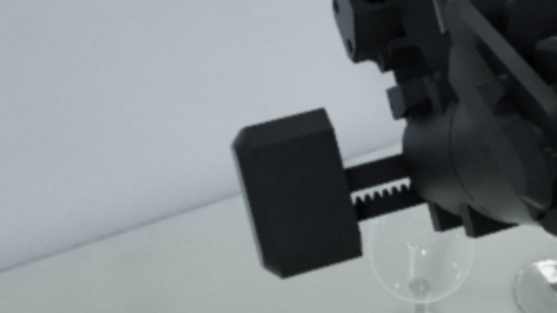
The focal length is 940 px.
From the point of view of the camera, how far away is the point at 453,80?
0.802ft

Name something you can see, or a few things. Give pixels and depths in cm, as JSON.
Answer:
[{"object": "clear wine glass", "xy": [404, 267], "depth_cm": 47.9}]

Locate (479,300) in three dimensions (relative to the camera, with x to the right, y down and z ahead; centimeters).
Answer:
(13.0, 9.3, 60.3)

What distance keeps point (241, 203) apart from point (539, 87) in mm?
478

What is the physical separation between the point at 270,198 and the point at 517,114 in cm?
15.6

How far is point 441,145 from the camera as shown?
324 millimetres

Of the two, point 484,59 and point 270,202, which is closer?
point 484,59

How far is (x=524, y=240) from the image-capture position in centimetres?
63.2

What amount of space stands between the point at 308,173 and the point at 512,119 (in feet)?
0.498

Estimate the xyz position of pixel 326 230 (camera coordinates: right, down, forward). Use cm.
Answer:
(1.9, 2.9, 36.5)

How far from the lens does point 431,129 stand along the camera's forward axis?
338 mm

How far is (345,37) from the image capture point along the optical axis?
36.1 cm

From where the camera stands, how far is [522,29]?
24.2cm

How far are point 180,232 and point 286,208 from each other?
0.315m

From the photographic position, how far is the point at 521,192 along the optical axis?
0.217 m

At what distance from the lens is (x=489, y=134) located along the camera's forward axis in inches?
8.96
